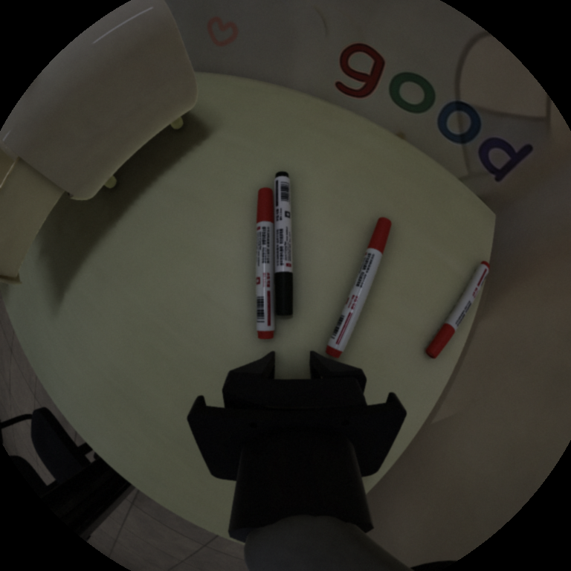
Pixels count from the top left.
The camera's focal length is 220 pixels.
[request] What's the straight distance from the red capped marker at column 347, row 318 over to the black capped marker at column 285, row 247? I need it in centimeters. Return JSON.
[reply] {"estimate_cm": 8.1}
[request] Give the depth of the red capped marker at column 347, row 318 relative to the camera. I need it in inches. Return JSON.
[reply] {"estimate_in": 7.2}
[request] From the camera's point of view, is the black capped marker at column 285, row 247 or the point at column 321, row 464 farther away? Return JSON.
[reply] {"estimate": "black capped marker at column 285, row 247"}
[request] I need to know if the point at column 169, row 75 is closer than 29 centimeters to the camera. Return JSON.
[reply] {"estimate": true}
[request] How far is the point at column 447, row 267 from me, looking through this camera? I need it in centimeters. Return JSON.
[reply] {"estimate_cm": 20.4}
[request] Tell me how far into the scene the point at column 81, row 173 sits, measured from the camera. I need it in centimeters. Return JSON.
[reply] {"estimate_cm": 13.1}
